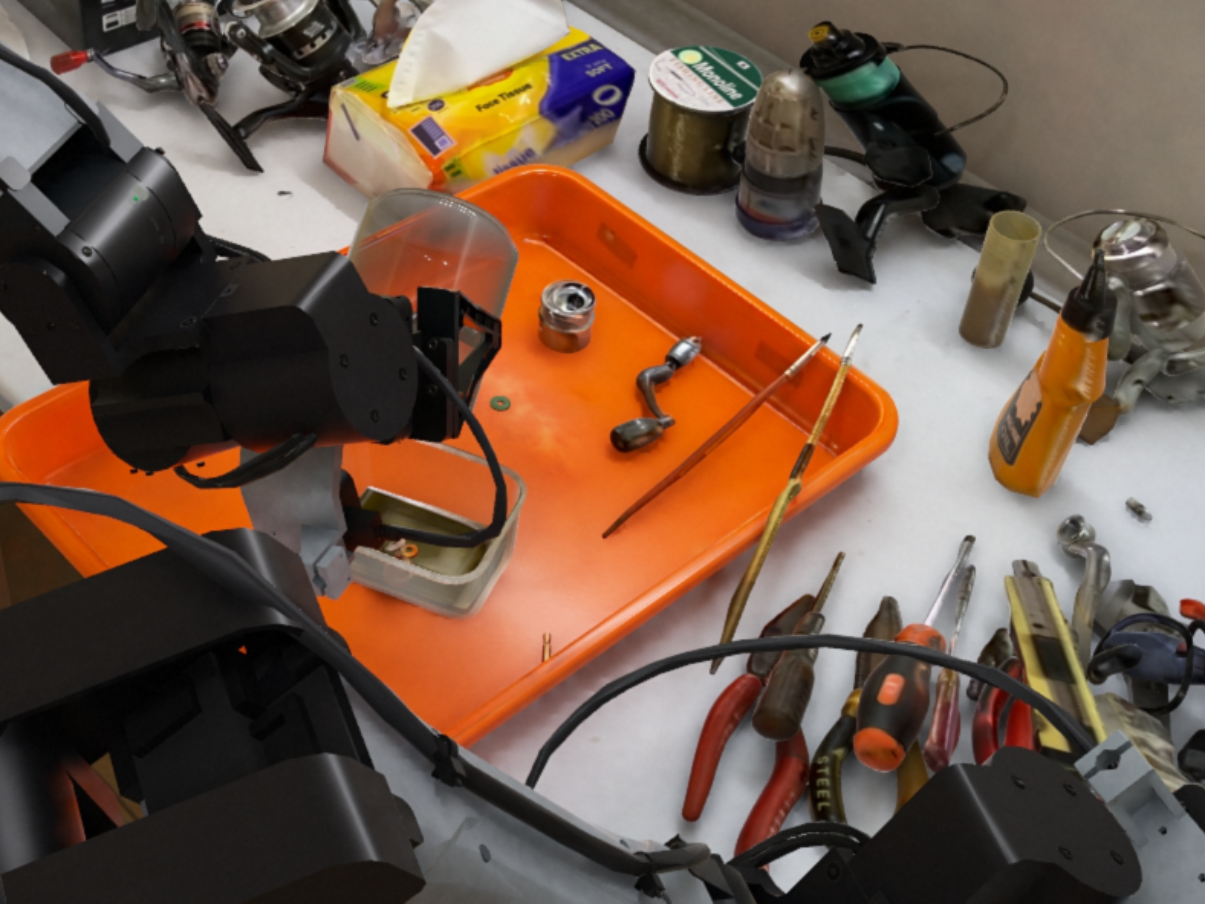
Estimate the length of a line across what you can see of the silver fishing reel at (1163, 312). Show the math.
True span ~ 11.3 cm
Edges: (1145, 212), (1180, 403)
Span in pixels = sqrt((1180 - 1145)**2 + (403 - 212)**2) = 194 px
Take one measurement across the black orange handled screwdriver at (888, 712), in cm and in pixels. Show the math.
True span ~ 3.2 cm
Edges: (857, 705), (923, 721)
Span in pixels = sqrt((923 - 857)**2 + (721 - 705)**2) = 68 px
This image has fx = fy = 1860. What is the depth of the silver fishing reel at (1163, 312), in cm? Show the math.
Distance from the camera = focal length * true span / span in pixels = 1860 * 11.3 / 194 = 108.3 cm
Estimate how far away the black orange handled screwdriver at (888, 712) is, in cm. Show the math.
Distance from the camera = focal length * true span / span in pixels = 1860 * 3.2 / 68 = 87.5 cm
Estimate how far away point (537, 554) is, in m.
0.965
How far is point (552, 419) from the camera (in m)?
1.039
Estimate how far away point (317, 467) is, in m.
0.822
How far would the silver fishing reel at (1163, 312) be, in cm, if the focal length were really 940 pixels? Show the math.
Distance from the camera = focal length * true span / span in pixels = 940 * 11.3 / 194 = 54.8 cm
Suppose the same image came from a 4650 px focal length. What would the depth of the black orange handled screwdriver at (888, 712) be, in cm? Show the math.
Distance from the camera = focal length * true span / span in pixels = 4650 * 3.2 / 68 = 218.8 cm
